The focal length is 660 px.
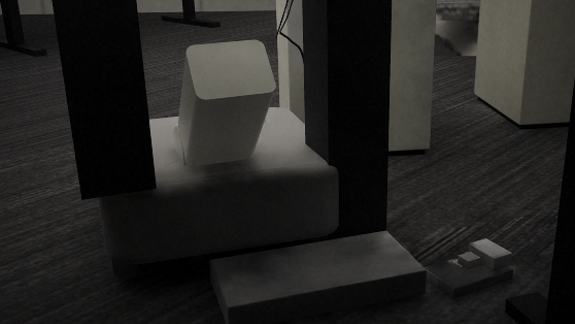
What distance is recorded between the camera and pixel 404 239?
1534 mm

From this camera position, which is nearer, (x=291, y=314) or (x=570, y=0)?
(x=291, y=314)

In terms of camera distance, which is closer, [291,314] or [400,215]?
[291,314]

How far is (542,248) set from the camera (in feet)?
4.842

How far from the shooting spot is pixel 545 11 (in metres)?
2.137

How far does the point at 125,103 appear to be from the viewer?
1.207 m

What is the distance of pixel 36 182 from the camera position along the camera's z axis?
195.5 centimetres

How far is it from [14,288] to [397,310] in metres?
0.792

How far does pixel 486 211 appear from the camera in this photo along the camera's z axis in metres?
1.669

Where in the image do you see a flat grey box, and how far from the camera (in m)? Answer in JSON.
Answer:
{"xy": [272, 292], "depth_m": 1.232}

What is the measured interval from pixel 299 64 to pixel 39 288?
95.7cm

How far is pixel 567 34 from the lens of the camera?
217.0 cm

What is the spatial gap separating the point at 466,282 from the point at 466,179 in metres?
0.623

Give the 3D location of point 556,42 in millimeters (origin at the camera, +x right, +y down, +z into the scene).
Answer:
(893, -394, 2176)

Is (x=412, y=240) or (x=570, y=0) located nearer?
(x=412, y=240)

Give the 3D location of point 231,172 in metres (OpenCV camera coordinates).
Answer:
(-0.115, 0.022, 1.350)

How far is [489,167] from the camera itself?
1.952m

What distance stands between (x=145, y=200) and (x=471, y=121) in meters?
1.473
